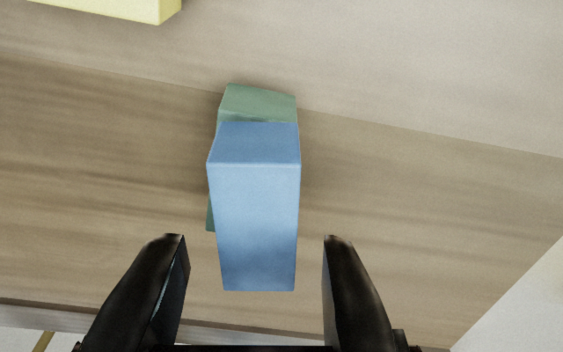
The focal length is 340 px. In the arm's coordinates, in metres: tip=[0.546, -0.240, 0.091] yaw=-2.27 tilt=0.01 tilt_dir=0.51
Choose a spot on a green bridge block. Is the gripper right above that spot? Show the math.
Green bridge block: at (276, 106)
Where the gripper would land: (258, 217)
Error right in the picture ≈ 0.009 m
Error up in the picture ≈ 0.047 m
Picture right, in the arm's axes = (cos(yaw), sin(yaw)) = (cos(-2.27), sin(-2.27)) = (-0.644, -0.765)
Picture up, in the arm's axes = (-sin(yaw), cos(yaw)) = (0.765, -0.644)
Move = error right × picture right + error up × picture up = 0.009 × (-0.644, -0.765) + 0.047 × (0.765, -0.644) = (0.030, -0.037) m
New position = tip + move = (0.546, -0.240) + (0.030, -0.037) = (0.576, -0.277) m
Length of the move = √(0.030² + (-0.037)²) = 0.048 m
Lined up (within 0.02 m)? 0.048 ≥ 0.02, so no
